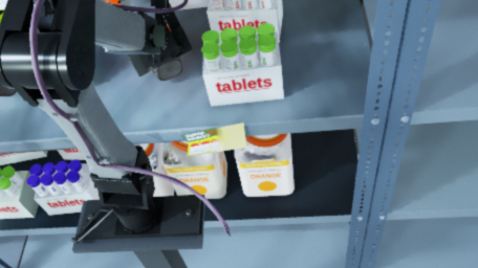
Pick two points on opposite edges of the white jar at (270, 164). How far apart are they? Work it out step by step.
Actual size ~ 13.0 cm
Opposite edges: (238, 167), (292, 163)
Size in the image = sqrt((292 - 238)**2 + (167 - 163)**2) = 54 px
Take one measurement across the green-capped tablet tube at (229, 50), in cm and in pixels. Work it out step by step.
Actual size ~ 5.5 cm
Opposite edges: (228, 39), (231, 70)
Size in the image = sqrt((231 - 228)**2 + (70 - 39)**2) = 31 px
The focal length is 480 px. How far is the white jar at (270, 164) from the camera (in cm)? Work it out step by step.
Depth = focal length * actual size / size in the image = 480 * 13.0 / 54 = 115.6 cm
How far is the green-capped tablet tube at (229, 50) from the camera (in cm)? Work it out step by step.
Depth = focal length * actual size / size in the image = 480 * 5.5 / 31 = 85.2 cm
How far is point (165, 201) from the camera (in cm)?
82.9
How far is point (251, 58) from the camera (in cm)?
86.1
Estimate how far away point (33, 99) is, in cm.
54.8
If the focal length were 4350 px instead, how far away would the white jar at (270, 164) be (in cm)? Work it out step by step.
Depth = focal length * actual size / size in the image = 4350 * 13.0 / 54 = 1047.2 cm
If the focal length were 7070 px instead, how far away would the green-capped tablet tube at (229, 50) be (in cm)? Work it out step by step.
Depth = focal length * actual size / size in the image = 7070 * 5.5 / 31 = 1254.4 cm
